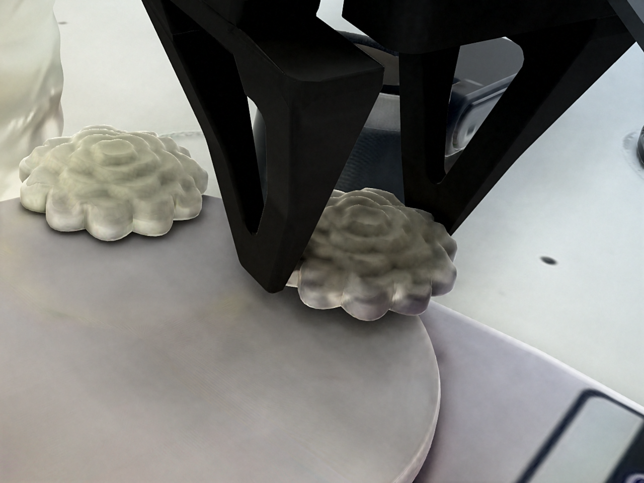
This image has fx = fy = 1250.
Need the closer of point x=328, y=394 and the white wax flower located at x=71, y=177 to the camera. Should be point x=328, y=394.
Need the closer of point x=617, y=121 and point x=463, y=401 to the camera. Should be point x=463, y=401.
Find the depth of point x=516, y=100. 0.283 meters, roughly.
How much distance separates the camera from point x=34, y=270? I'd estimate 0.297 meters.
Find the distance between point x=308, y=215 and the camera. It's about 0.264 meters away.
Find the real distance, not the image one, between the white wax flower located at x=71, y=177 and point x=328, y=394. I get 0.091 meters.
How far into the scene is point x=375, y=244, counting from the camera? That's 0.292 meters.
